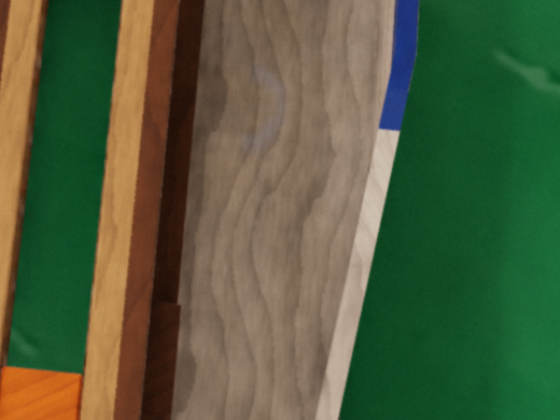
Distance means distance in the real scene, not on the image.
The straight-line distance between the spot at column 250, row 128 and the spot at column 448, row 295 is three inches.
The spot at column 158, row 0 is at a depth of thirty inches.
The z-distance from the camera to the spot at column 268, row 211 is thirty-two inches.
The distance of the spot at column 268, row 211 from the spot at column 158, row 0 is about three inches.
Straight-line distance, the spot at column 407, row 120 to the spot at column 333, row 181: four inches.
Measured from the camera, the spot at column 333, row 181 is thirty-two inches away.
